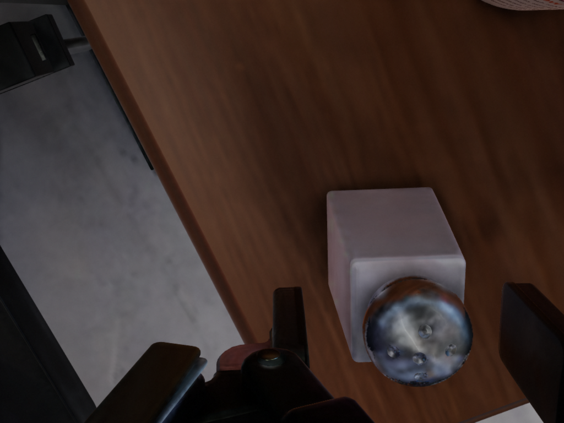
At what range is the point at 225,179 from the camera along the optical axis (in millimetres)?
213

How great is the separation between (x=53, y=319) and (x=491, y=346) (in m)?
0.945

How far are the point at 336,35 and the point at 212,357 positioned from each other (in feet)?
3.053

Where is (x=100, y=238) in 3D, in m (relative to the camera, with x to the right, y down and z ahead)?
(-0.288, 0.042, 1.008)

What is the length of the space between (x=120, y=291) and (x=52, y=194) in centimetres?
18.9

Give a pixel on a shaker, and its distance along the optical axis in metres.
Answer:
(420,302), 0.142 metres

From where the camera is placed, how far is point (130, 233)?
1.006 meters

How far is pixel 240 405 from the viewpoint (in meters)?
0.116

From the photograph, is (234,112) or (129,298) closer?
(234,112)

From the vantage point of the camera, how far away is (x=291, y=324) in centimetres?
14.0

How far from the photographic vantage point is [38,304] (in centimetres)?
104.2

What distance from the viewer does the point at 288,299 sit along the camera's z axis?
0.154 meters

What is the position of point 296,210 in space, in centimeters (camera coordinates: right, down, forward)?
(0.5, 0.0, 21.6)

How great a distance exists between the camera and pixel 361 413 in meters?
0.096

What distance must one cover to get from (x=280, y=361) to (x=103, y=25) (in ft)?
0.423

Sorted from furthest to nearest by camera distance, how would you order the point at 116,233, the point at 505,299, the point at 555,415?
the point at 116,233 > the point at 505,299 > the point at 555,415

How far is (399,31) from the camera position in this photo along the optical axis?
199 millimetres
